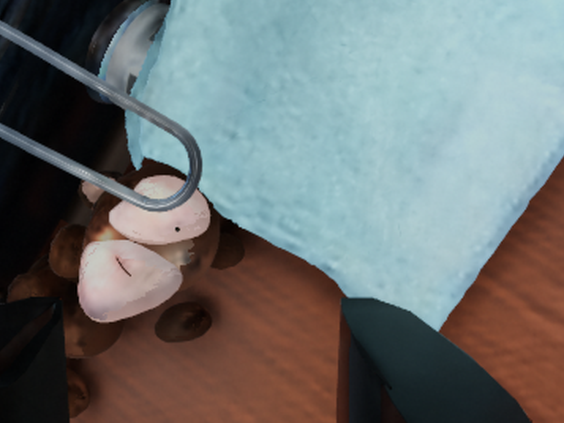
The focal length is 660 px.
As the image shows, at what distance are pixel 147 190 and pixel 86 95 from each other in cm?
3.2

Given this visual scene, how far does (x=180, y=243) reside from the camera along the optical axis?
0.534 ft

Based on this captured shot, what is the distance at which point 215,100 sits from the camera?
14.4cm

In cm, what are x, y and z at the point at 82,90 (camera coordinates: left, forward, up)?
(5.0, 16.2, 3.0)

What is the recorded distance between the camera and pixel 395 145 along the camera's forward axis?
16.5 cm

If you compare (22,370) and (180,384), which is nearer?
(22,370)

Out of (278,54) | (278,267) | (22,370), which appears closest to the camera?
(22,370)

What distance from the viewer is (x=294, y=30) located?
149mm

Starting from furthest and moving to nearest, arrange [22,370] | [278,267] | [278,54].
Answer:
[278,267] → [278,54] → [22,370]

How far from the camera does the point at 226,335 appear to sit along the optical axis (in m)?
0.188

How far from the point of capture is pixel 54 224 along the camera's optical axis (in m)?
0.193

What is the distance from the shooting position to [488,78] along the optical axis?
160 mm

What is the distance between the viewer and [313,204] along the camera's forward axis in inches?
6.30

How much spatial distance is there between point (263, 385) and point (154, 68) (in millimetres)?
94

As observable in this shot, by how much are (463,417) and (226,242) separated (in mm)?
109

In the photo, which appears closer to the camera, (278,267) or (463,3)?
(463,3)

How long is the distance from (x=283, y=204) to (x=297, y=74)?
3.1 centimetres

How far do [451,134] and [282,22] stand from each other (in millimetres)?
51

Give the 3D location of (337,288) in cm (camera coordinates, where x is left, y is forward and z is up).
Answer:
(-1.5, 18.1, -2.0)

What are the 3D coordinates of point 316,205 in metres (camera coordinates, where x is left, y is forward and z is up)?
(-0.008, 0.160, 0.002)

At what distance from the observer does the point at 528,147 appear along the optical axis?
159 millimetres

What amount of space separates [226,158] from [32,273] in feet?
0.226
